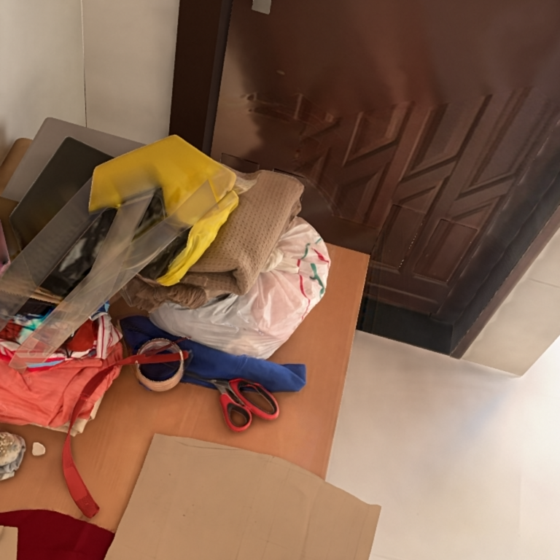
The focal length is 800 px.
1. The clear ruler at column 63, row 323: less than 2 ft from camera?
No
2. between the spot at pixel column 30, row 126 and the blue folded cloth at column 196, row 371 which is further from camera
The spot at pixel column 30, row 126 is more distant.
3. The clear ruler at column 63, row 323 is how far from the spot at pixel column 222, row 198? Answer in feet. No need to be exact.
About 1 ft.
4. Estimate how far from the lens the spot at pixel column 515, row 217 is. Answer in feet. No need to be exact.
Its depth is about 7 ft.
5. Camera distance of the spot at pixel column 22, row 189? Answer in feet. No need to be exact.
5 ft from the camera.
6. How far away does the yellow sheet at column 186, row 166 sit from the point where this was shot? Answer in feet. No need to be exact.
About 5 ft.
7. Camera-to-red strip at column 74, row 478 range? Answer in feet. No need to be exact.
Close to 4 ft.
